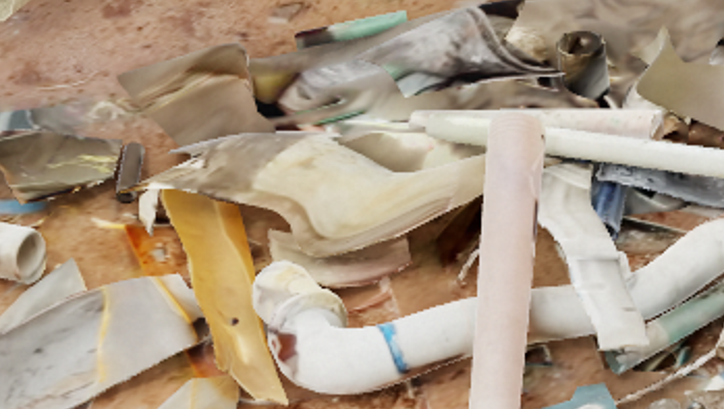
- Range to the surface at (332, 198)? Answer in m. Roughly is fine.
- 2.4 metres
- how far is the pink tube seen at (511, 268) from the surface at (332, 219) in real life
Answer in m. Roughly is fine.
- 0.2 metres
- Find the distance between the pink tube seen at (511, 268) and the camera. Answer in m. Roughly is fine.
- 2.2 metres
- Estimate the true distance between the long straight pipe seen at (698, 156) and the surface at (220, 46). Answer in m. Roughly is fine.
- 0.4 metres
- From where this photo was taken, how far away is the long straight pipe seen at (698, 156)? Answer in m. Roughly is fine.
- 2.3 metres
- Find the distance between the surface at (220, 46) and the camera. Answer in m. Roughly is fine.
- 2.5 metres
